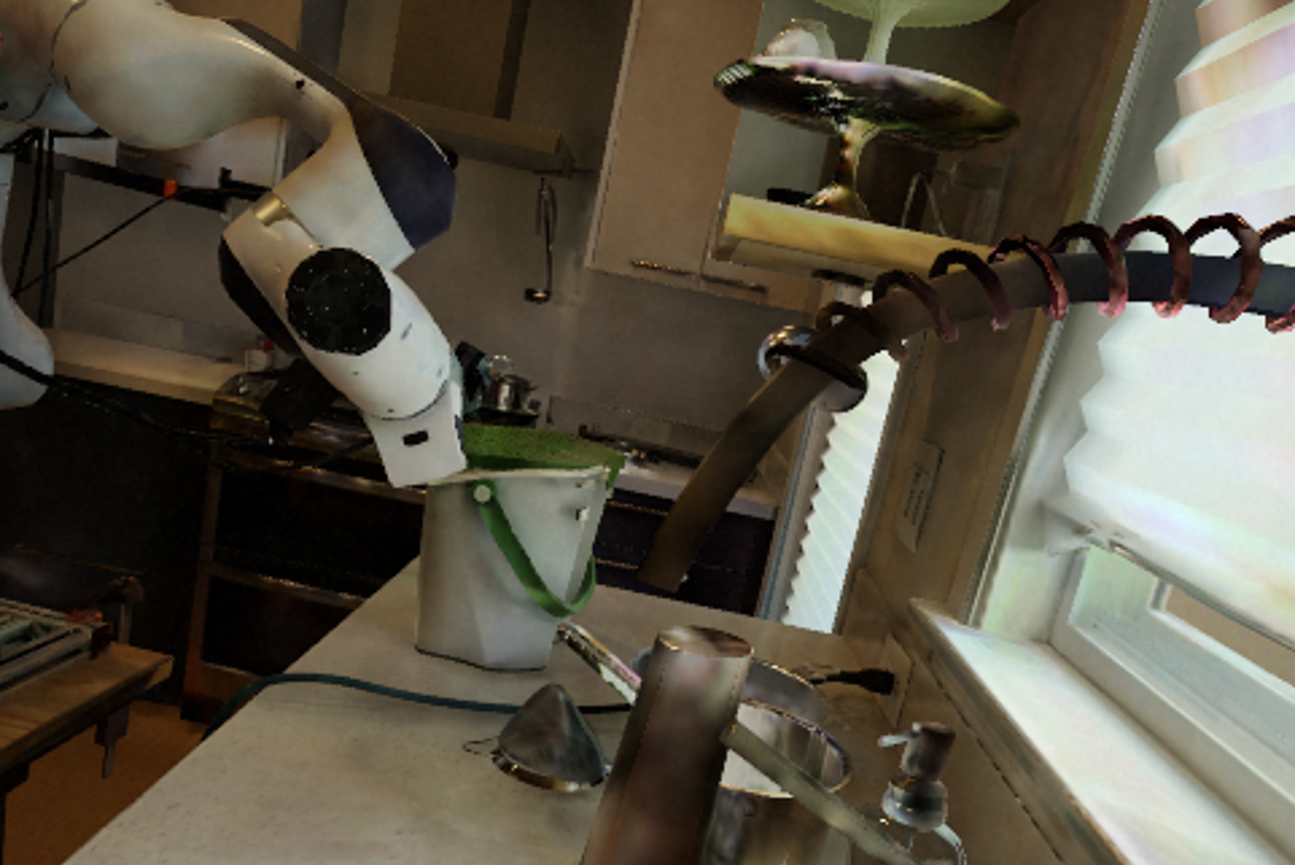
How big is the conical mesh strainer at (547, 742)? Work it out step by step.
Real size ≈ 9.4 cm
Endpoints: (514, 714), (598, 784)
Size in the image = √((598 − 514)² + (784 − 714)²) = 109 px
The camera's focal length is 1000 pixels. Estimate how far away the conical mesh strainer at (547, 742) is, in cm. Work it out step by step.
Distance = focal length × real size ÷ size in the image = 1000 × 9.4 ÷ 109 = 86.2 cm
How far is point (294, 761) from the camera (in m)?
0.799
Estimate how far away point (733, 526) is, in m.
2.597
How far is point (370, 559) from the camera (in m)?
2.556
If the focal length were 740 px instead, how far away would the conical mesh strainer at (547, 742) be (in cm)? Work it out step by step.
Distance = focal length × real size ÷ size in the image = 740 × 9.4 ÷ 109 = 63.8 cm
